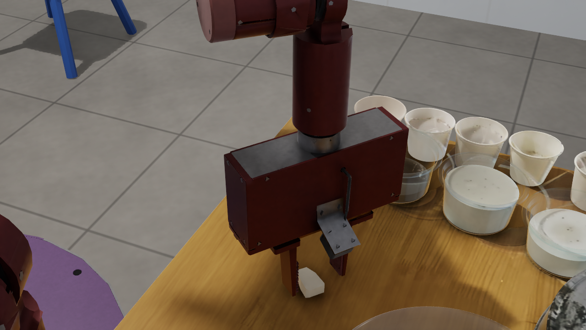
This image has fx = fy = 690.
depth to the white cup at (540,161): 2.7 ft
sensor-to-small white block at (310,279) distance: 2.3 ft
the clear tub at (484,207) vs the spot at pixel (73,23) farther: the spot at pixel (73,23)
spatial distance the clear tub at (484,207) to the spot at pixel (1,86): 5.4 ft
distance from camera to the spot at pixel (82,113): 6.1 ft
